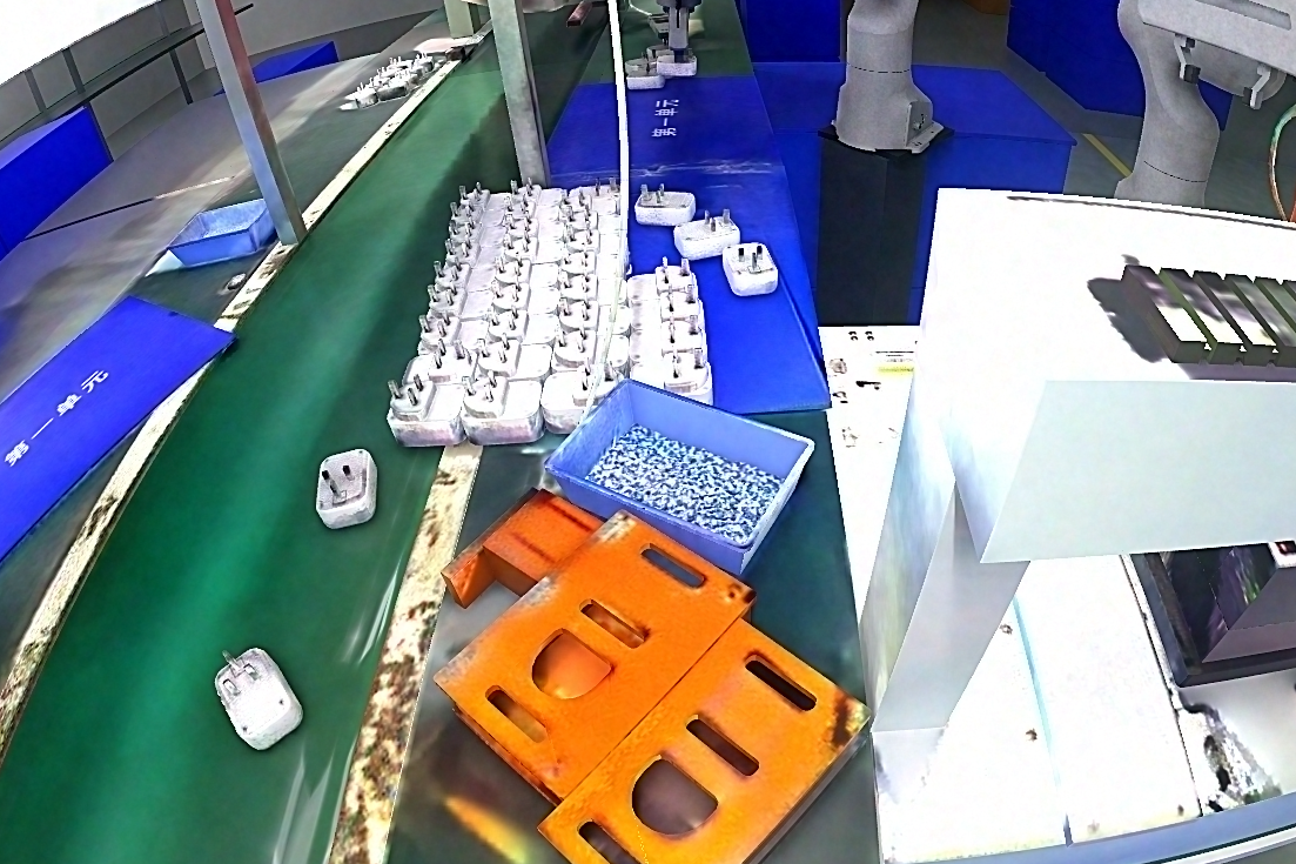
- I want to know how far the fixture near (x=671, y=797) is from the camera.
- approximately 47.1 centimeters
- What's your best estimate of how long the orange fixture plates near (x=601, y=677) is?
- approximately 19.9 centimeters
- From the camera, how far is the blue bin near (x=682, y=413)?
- approximately 68.9 centimeters
